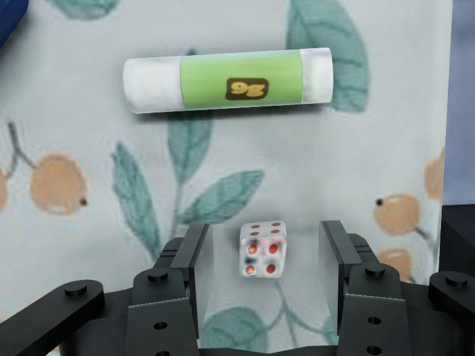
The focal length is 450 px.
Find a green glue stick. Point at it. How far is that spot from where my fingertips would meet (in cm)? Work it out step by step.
Where the fingertips would meet: at (266, 254), depth ≈ 15.3 cm
Green glue stick: at (214, 73), depth ≈ 14.0 cm
Ahead = object depth - fingertip depth = 14.0 - 15.3 = -1.3 cm
Right of the fingertips ≈ -1.6 cm
Down from the fingertips ≈ -5.9 cm
Total distance = sqrt(ahead^2 + right^2 + down^2) = sqrt((-1.3)^2 + (-1.6)^2 + (-5.9)^2) = 6.2 cm
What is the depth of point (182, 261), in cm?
12.4
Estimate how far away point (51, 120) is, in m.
0.161
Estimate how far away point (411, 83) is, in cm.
15.9
